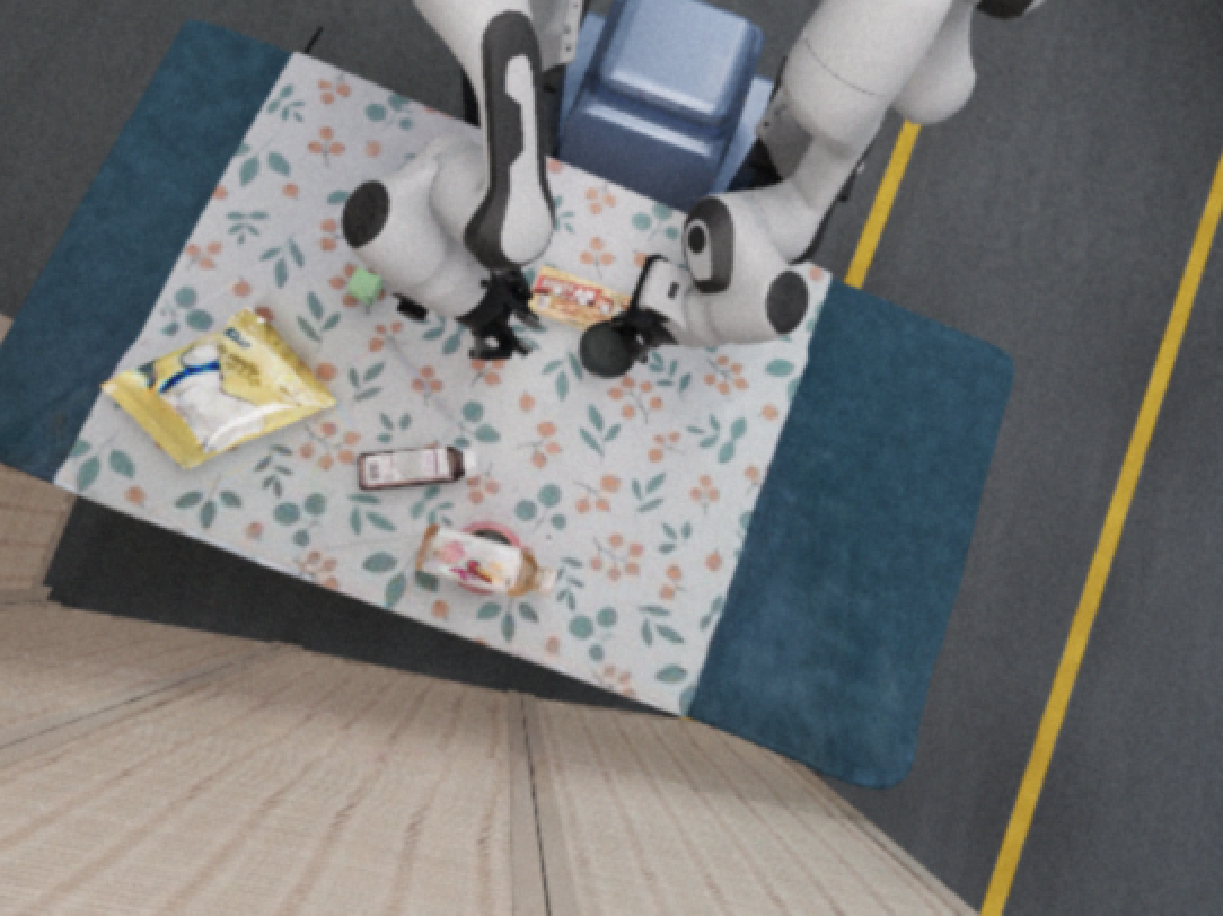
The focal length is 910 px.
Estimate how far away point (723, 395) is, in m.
1.396
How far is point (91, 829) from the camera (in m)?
0.670
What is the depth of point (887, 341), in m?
1.456
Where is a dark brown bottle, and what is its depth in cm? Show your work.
Position in the image: (386, 470)
Opposite edges: (359, 473), (464, 464)
Span in pixels = sqrt((464 - 359)^2 + (473 - 464)^2) = 105 px
Physical span ≈ 14.2 cm
Distance = focal length * physical span / span in pixels = 910 * 14.2 / 105 = 123.1 cm
